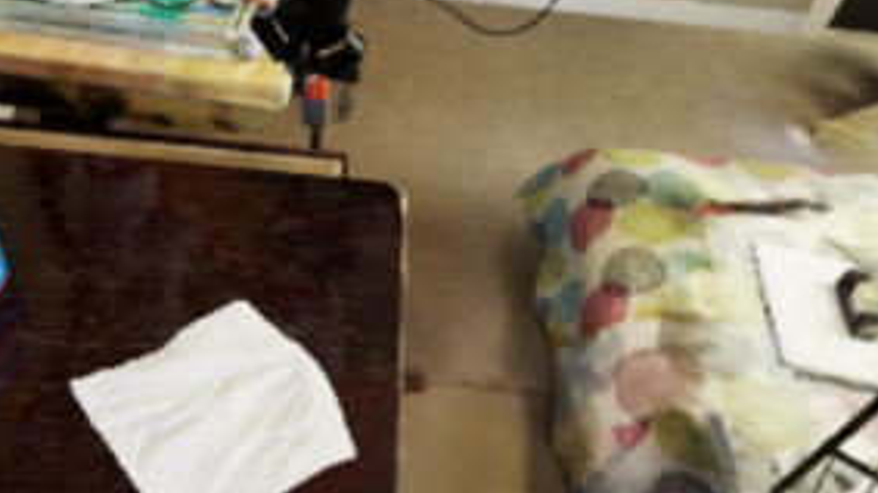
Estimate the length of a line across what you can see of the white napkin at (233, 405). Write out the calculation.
True size ~ 19.6 cm
Opposite edges: (127, 474), (311, 356)
Apparent size = sqrt((311 - 127)**2 + (474 - 356)**2) = 219 px
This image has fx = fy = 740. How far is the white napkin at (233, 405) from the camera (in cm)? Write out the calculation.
Distance = focal length * true size / apparent size = 740 * 19.6 / 219 = 66.2 cm
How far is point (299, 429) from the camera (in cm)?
64.7
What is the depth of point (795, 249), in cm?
137.6
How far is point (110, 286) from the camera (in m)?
0.745
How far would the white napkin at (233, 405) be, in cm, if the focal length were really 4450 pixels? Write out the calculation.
Distance = focal length * true size / apparent size = 4450 * 19.6 / 219 = 398.3 cm
